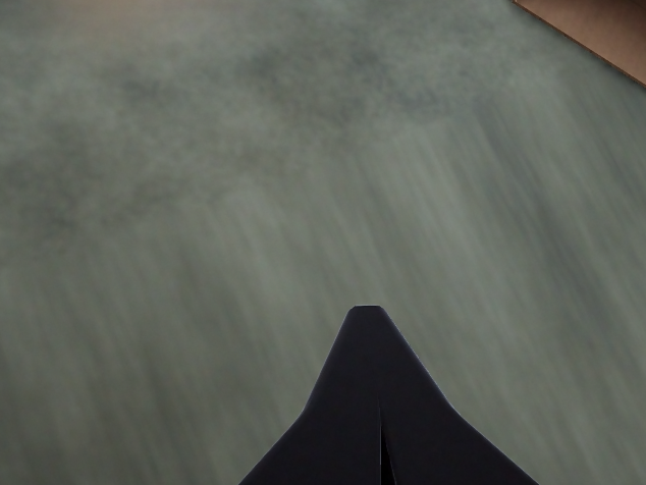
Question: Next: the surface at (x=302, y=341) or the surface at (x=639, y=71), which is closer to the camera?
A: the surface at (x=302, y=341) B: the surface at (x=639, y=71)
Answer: A

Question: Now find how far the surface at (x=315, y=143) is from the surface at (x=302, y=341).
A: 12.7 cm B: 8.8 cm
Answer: A

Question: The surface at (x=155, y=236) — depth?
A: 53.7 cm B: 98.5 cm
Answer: A

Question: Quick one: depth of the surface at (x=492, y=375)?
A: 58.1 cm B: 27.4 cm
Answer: A

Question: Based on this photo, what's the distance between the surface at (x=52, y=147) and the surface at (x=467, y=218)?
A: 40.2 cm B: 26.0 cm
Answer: B

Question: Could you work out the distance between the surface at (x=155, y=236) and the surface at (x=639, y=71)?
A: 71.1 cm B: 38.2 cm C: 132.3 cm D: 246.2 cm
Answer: B

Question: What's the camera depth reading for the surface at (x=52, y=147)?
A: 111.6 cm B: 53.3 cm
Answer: B

